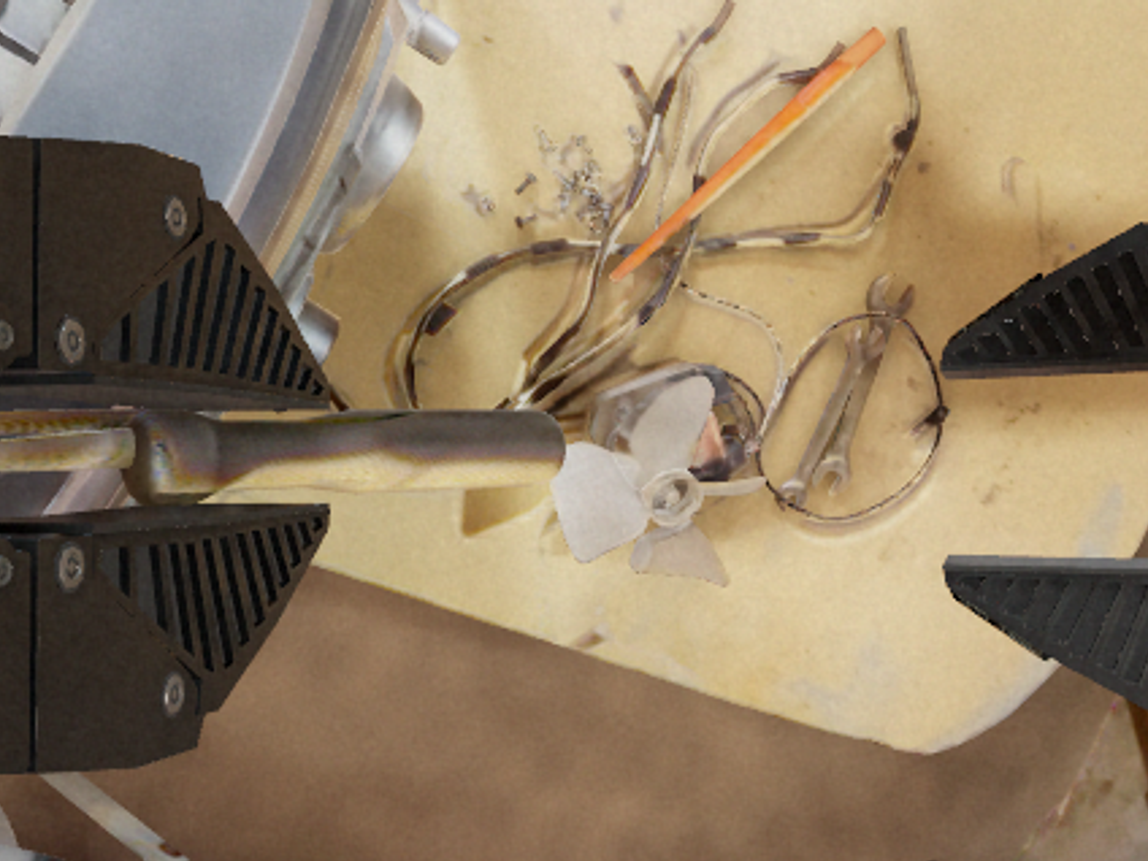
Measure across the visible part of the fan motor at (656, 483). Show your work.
Actual size ≈ 10.7 cm
Opposite edges: (640, 573), (679, 362)
Apparent size = √((679 - 640)² + (573 - 362)²) = 215 px
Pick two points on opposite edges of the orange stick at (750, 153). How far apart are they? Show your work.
Actual size ≈ 17.5 cm
Opposite edges: (613, 281), (881, 32)
Apparent size = √((881 - 613)² + (281 - 32)²) = 366 px
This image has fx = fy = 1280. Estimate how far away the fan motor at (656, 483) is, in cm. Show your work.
Distance = focal length · actual size / apparent size = 1280 · 10.7 / 215 = 63.7 cm
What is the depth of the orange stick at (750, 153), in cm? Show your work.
Distance = focal length · actual size / apparent size = 1280 · 17.5 / 366 = 61.2 cm
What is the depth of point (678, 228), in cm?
61.1
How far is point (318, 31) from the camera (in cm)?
24.7
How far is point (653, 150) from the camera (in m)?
0.597
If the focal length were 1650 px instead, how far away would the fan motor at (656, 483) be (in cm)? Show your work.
Distance = focal length · actual size / apparent size = 1650 · 10.7 / 215 = 82.1 cm
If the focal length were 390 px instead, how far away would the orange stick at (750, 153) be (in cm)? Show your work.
Distance = focal length · actual size / apparent size = 390 · 17.5 / 366 = 18.6 cm
